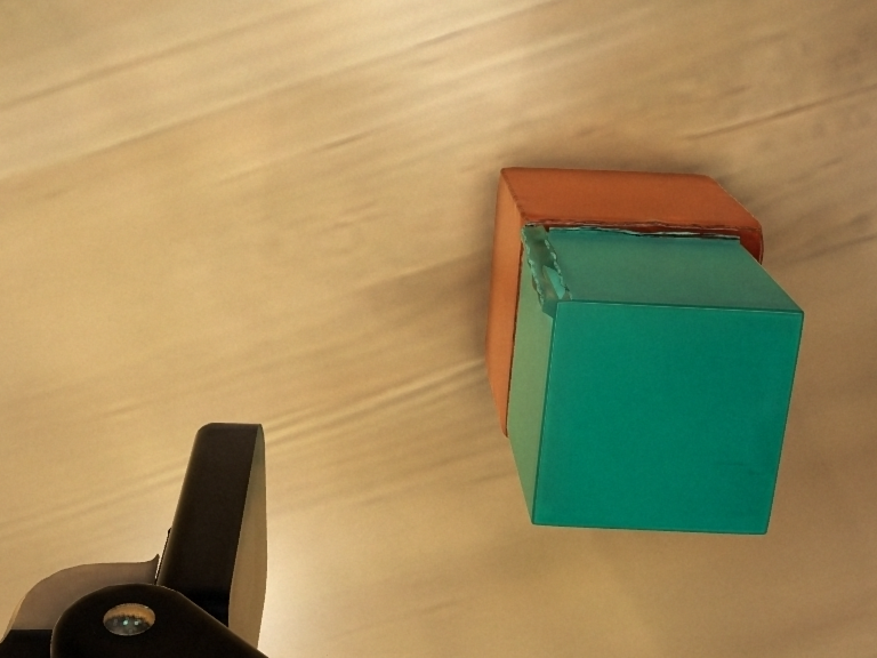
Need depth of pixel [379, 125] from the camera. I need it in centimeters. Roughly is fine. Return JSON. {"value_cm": 33}
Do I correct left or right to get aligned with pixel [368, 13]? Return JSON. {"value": "left"}
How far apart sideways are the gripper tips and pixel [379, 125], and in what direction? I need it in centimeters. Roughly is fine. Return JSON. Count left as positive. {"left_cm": 3}
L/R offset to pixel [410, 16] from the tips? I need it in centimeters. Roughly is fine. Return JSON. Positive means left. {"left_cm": 2}
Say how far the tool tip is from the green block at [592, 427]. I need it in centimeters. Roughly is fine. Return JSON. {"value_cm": 8}
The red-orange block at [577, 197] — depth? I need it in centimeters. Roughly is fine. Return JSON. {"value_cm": 30}
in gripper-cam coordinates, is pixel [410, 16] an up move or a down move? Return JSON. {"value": "up"}
